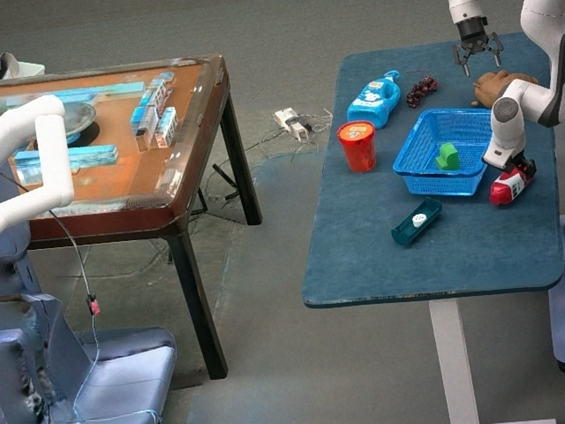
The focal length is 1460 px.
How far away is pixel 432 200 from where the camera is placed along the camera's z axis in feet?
13.819

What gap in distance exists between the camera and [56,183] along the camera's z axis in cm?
401.1

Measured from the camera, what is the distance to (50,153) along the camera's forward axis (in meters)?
4.035

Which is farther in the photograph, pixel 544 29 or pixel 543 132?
pixel 543 132

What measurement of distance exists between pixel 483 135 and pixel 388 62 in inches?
25.05

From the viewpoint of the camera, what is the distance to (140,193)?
4.644m

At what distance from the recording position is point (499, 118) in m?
3.897

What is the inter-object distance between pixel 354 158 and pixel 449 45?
2.630ft

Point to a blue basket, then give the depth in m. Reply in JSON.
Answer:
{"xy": [416, 154], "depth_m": 4.407}

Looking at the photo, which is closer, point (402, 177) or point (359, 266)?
point (359, 266)

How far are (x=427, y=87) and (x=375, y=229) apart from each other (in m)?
0.759

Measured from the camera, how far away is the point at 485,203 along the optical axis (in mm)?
4222

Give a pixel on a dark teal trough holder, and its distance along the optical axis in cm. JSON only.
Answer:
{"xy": [409, 228], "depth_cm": 418.0}

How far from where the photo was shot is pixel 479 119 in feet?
14.602

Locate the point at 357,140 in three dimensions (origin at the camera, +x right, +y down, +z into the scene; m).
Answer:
(0.225, -0.217, 4.411)

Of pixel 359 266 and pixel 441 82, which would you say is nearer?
pixel 359 266

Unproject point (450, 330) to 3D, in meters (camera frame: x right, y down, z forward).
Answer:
(0.485, 0.342, 4.206)

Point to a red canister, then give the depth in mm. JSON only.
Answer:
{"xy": [362, 156], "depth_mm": 4454}

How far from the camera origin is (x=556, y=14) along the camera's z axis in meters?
3.836

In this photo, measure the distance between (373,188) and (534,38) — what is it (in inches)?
30.29
